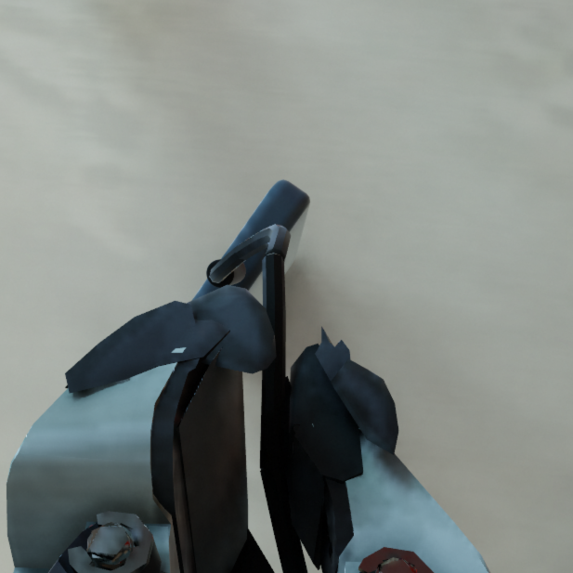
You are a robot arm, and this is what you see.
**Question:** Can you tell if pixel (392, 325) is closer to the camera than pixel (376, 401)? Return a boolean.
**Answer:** false

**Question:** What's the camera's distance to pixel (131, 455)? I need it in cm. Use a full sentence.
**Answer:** Pixel (131, 455) is at a depth of 8.3 cm.

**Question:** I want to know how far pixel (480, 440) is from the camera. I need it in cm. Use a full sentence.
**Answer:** The depth of pixel (480, 440) is 30.0 cm.

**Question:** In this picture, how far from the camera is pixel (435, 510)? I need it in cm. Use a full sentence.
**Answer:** The estimated depth of pixel (435, 510) from the camera is 10.0 cm.

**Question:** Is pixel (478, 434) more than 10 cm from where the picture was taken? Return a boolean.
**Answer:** true

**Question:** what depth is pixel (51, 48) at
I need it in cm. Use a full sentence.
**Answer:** From the viewpoint of this photo, pixel (51, 48) is 33.2 cm away.

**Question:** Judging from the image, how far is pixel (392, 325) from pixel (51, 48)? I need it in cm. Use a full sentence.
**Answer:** The vector from pixel (392, 325) to pixel (51, 48) has a length of 19.2 cm.

